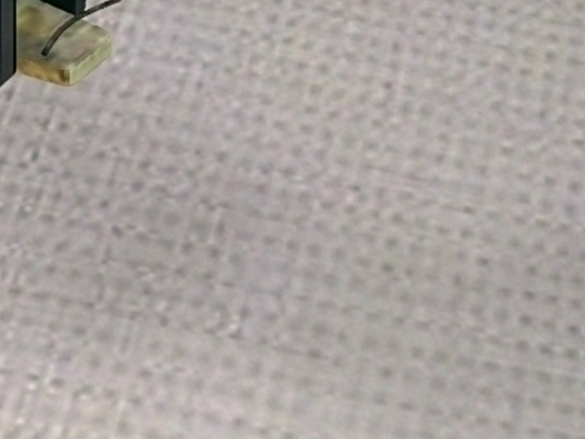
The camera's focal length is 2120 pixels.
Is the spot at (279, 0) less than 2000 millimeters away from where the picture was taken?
Yes
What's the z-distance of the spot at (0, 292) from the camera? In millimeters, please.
676 millimeters
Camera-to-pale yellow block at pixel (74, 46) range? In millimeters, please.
599 millimeters
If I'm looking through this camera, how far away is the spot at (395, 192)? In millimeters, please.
728 millimeters
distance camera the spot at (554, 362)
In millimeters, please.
678 millimeters
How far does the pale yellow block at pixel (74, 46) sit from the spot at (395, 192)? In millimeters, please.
167 millimeters
